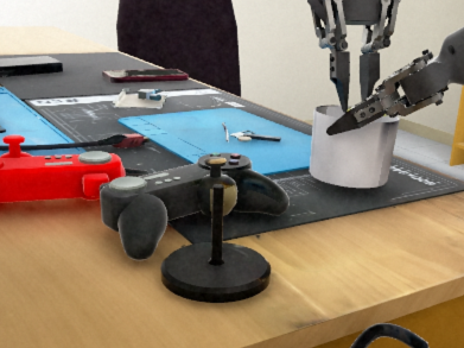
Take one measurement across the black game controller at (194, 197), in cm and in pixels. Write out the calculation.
Actual span ≈ 14.5 cm
Edges: (108, 226), (263, 175)
Apparent span = √((263 - 108)² + (226 - 175)²) = 163 px
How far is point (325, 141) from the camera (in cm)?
62.3
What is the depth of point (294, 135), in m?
0.841
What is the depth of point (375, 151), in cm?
61.6
